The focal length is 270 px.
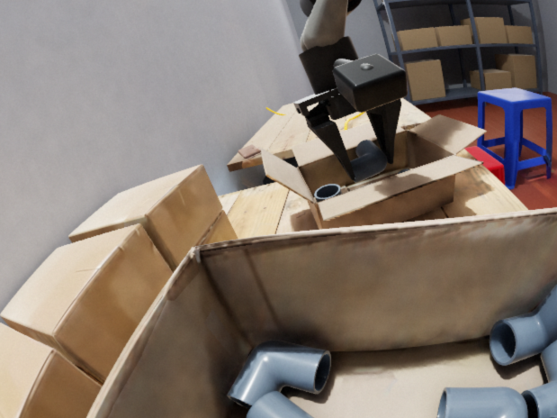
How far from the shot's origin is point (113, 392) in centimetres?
6.7

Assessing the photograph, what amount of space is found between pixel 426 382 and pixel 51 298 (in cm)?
23.3

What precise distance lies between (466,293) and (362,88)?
13.5cm

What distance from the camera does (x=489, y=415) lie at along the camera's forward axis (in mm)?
65

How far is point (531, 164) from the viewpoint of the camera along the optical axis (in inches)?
36.40

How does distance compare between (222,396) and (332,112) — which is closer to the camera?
(222,396)

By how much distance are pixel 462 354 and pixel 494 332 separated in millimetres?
23

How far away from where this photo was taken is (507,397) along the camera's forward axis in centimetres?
6.7

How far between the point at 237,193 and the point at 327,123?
264 mm

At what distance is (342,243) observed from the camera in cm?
10.2

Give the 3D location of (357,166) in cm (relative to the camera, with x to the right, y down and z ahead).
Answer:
(8.5, -4.7, 28.2)

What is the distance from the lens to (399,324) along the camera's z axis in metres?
0.125

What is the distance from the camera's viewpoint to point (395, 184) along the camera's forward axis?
0.210 m

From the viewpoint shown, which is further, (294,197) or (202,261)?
(294,197)

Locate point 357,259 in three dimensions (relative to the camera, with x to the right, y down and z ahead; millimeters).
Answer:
(32, 21, 105)

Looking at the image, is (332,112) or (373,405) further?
(332,112)

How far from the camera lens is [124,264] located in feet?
0.508
